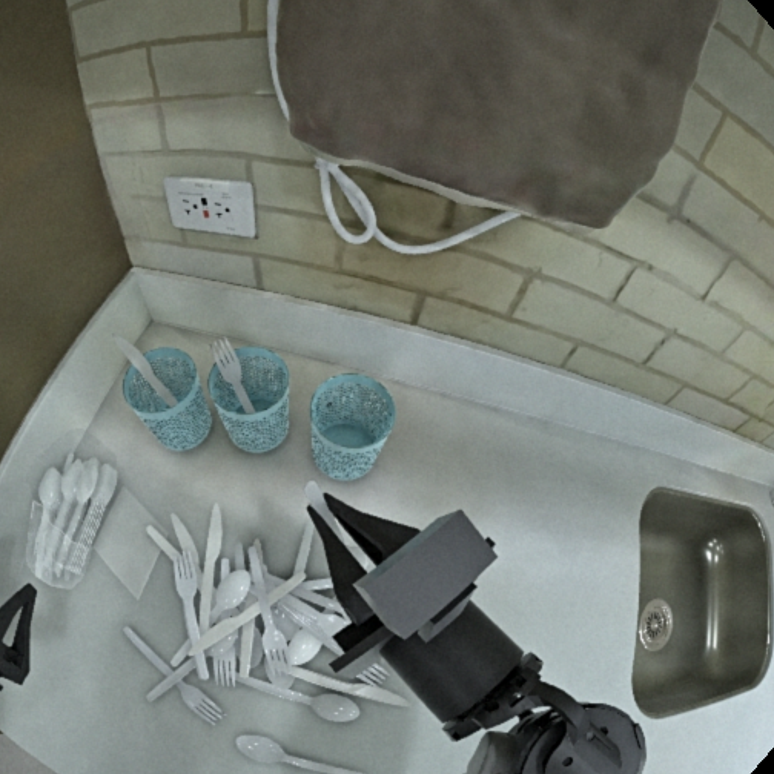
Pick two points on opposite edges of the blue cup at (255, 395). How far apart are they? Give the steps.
Physical size: about 12.9 cm
Edge pixels: (233, 350), (278, 443)
Size in the image = sqrt((278 - 233)^2 + (443 - 350)^2) = 103 px
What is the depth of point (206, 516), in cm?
43.8
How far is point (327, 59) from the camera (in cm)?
15.2
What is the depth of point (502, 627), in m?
0.382
